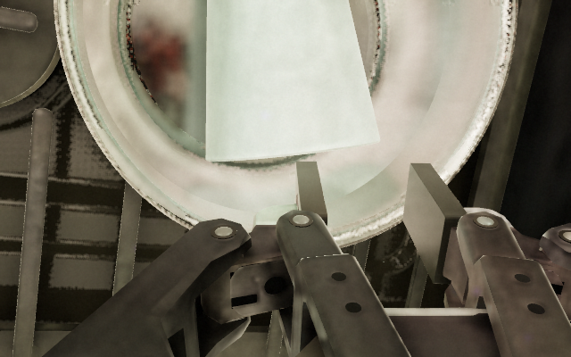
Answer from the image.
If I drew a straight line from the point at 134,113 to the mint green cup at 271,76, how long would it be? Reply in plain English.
3.4in
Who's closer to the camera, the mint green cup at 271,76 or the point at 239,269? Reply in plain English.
The point at 239,269 is the nearer one.
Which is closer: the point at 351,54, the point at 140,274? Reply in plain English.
That would be the point at 140,274.
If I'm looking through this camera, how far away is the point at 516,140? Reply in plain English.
That's 14.5in.
